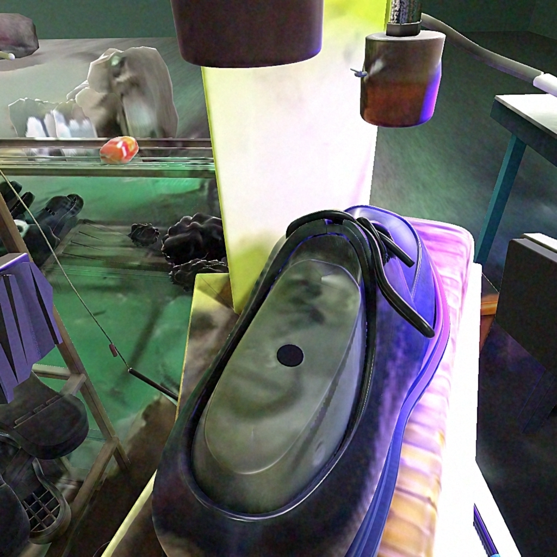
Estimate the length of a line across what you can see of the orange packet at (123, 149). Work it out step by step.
True span ≈ 14.9 cm
Edges: (99, 151), (138, 149)
Apparent span = sqrt((138 - 99)^2 + (151 - 149)^2) = 39 px
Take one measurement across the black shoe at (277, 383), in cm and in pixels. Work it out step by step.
True span ≈ 8.2 cm
Edges: (213, 359), (394, 428)
Apparent span = sqrt((394 - 213)^2 + (428 - 359)^2) = 194 px
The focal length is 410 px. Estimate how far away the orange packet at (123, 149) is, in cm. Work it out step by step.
Distance = focal length * true span / apparent span = 410 * 14.9 / 39 = 156.6 cm
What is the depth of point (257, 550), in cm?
10.9
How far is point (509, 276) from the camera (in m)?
0.08
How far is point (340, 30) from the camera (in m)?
0.37
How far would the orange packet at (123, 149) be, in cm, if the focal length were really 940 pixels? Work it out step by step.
Distance = focal length * true span / apparent span = 940 * 14.9 / 39 = 359.1 cm
